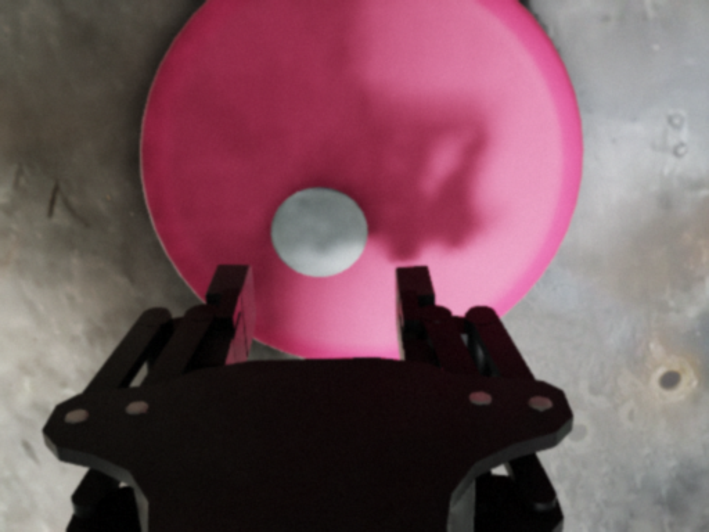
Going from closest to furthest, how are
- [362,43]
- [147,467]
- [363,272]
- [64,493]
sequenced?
1. [147,467]
2. [362,43]
3. [363,272]
4. [64,493]

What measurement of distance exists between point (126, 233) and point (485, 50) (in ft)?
0.382

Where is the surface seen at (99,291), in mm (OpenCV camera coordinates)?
(-79, 8, 253)

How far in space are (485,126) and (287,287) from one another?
0.241ft

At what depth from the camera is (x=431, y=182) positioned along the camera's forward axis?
0.749 feet

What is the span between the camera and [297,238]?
0.763ft

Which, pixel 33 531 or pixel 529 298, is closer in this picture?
pixel 529 298

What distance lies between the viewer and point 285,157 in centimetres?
22.5

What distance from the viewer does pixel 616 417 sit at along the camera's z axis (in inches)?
10.76

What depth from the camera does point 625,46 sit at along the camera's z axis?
22.2 centimetres

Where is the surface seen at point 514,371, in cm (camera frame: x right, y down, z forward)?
(3.1, 2.1, 15.9)

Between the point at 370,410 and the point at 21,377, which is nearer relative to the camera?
the point at 370,410

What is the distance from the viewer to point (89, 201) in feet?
0.789

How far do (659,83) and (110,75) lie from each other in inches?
5.97

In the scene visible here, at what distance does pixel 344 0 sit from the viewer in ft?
0.682

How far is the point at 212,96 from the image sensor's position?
8.58 inches

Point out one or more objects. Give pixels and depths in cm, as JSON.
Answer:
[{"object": "light grey disc", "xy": [330, 245], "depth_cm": 23.4}]

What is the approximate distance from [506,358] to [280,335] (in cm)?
9.9
